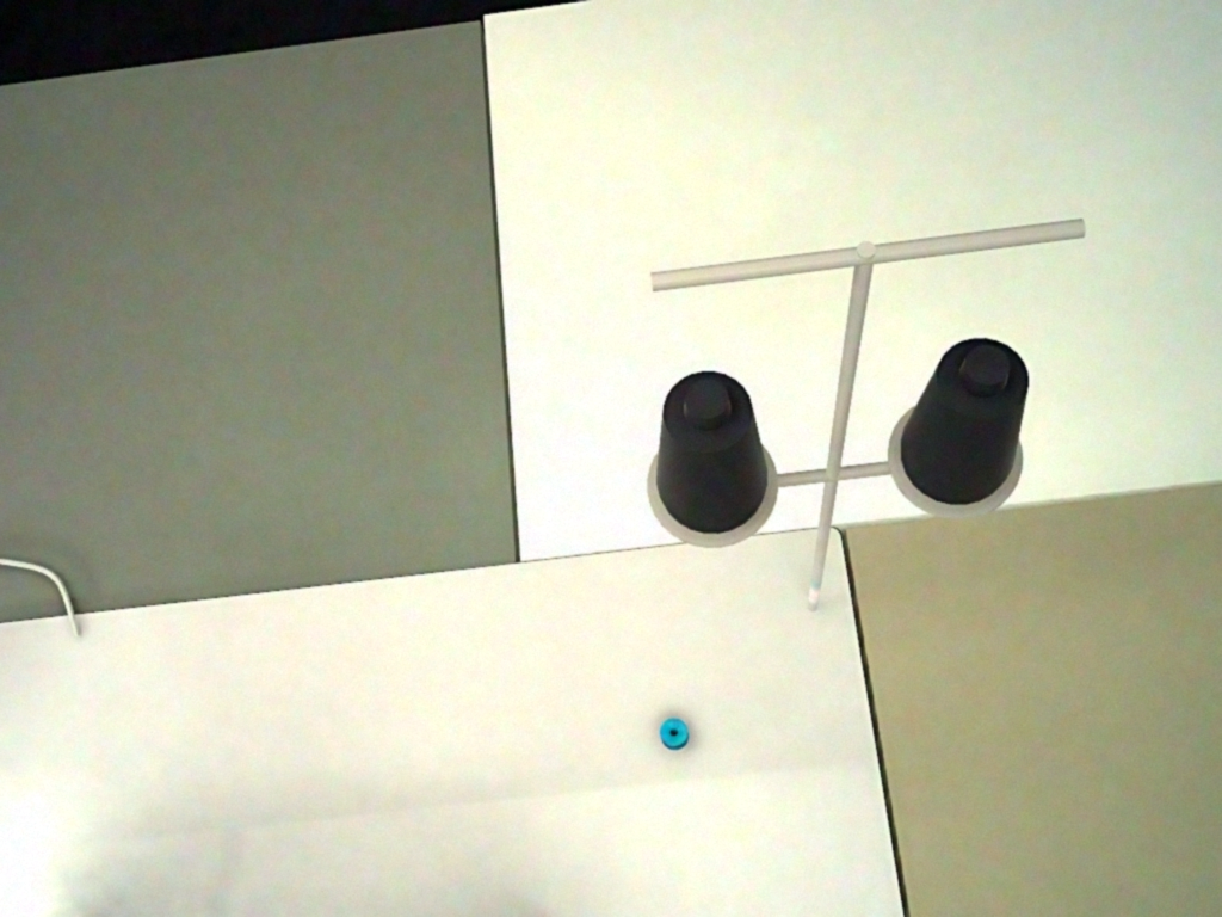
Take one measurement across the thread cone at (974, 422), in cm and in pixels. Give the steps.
True span ≈ 5.6 cm
Endpoints: (915, 408), (1019, 433)
Span in the image = √((1019 − 915)² + (433 − 408)²) = 107 px
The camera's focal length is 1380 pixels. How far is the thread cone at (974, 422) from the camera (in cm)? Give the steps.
Distance = focal length × true span / span in the image = 1380 × 5.6 / 107 = 72.2 cm
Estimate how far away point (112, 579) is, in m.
1.120
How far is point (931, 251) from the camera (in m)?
0.572
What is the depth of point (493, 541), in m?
1.103
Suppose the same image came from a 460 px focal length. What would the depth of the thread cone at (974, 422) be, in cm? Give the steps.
Distance = focal length × true span / span in the image = 460 × 5.6 / 107 = 24.1 cm
